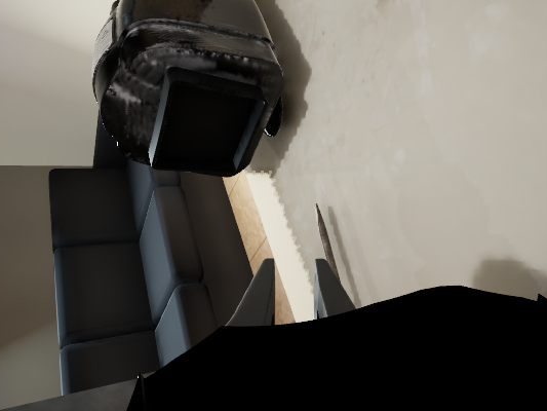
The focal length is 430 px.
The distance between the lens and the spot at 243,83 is 10.9 inches.
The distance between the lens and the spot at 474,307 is 0.6 inches.
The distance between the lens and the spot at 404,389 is 0.7 inches.
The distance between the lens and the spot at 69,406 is 17.7 inches.
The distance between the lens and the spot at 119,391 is 18.7 inches.
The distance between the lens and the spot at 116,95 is 10.4 inches.
